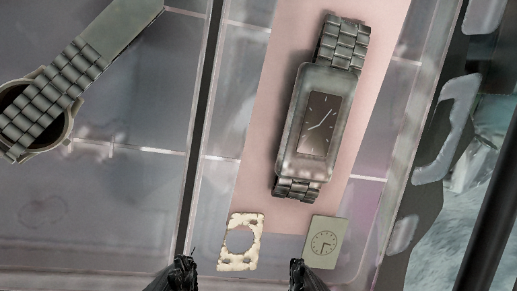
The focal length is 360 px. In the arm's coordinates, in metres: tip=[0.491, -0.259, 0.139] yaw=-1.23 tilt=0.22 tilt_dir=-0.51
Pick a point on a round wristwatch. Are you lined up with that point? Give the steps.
Round wristwatch: at (31, 124)
Spot straight below the gripper: (220, 184)
Error right in the image ≈ -0.070 m
Error up in the image ≈ 0.028 m
Image right, in the arm's axes = (cos(yaw), sin(yaw)) = (cos(-1.23), sin(-1.23)) = (0.334, -0.942)
Image up, in the arm's axes = (-sin(yaw), cos(yaw)) = (0.942, 0.334)
Move = error right * image right + error up * image up = -0.070 * (0.334, -0.942) + 0.028 * (0.942, 0.334) = (0.003, 0.075) m
New position = tip + move = (0.491, -0.259) + (0.003, 0.075) = (0.494, -0.184) m
Length of the move = sqrt(0.003^2 + 0.075^2) = 0.075 m
Lined up (within 0.02 m)? 0.075 >= 0.02, so no
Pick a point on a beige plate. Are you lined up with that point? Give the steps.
Beige plate: at (236, 264)
Spot straight below the gripper: (220, 184)
Error right in the image ≈ 0.008 m
Error up in the image ≈ -0.039 m
Image right, in the arm's axes = (cos(yaw), sin(yaw)) = (cos(-1.23), sin(-1.23)) = (0.334, -0.942)
Image up, in the arm's axes = (-sin(yaw), cos(yaw)) = (0.942, 0.334)
Move = error right * image right + error up * image up = 0.008 * (0.334, -0.942) + (-0.039) * (0.942, 0.334) = (-0.034, -0.021) m
New position = tip + move = (0.491, -0.259) + (-0.034, -0.021) = (0.457, -0.280) m
Length of the move = sqrt((-0.034)^2 + (-0.021)^2) = 0.040 m
Lined up (within 0.02 m)? 0.040 >= 0.02, so no
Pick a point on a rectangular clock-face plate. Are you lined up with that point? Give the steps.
Rectangular clock-face plate: at (329, 242)
Spot straight below the gripper: (220, 184)
Error right in the image ≈ 0.053 m
Error up in the image ≈ -0.029 m
Image right, in the arm's axes = (cos(yaw), sin(yaw)) = (cos(-1.23), sin(-1.23)) = (0.334, -0.942)
Image up, in the arm's axes = (-sin(yaw), cos(yaw)) = (0.942, 0.334)
Move = error right * image right + error up * image up = 0.053 * (0.334, -0.942) + (-0.029) * (0.942, 0.334) = (-0.010, -0.060) m
New position = tip + move = (0.491, -0.259) + (-0.010, -0.060) = (0.481, -0.319) m
Length of the move = sqrt((-0.010)^2 + (-0.060)^2) = 0.061 m
Lined up (within 0.02 m)? 0.061 >= 0.02, so no
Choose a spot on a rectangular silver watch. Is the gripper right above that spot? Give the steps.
Rectangular silver watch: at (300, 149)
Spot straight below the gripper: (220, 184)
Error right in the image ≈ 0.030 m
Error up in the image ≈ 0.020 m
Image right, in the arm's axes = (cos(yaw), sin(yaw)) = (cos(-1.23), sin(-1.23)) = (0.334, -0.942)
Image up, in the arm's axes = (-sin(yaw), cos(yaw)) = (0.942, 0.334)
Move = error right * image right + error up * image up = 0.030 * (0.334, -0.942) + 0.020 * (0.942, 0.334) = (0.029, -0.022) m
New position = tip + move = (0.491, -0.259) + (0.029, -0.022) = (0.520, -0.281) m
Length of the move = sqrt(0.029^2 + (-0.022)^2) = 0.036 m
Lined up (within 0.02 m)? 0.036 >= 0.02, so no
